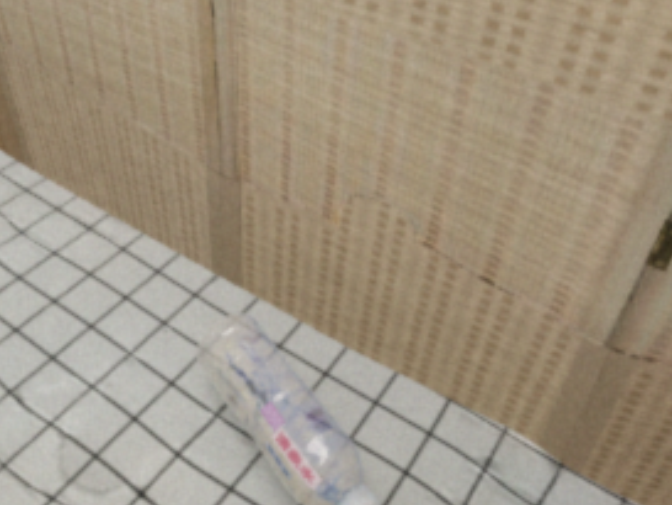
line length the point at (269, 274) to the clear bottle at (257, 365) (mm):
475
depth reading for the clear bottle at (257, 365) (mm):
521
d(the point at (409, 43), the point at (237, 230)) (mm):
423
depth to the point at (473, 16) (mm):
579
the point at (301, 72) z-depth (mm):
720
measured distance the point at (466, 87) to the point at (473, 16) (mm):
73
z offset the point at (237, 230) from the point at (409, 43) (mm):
326
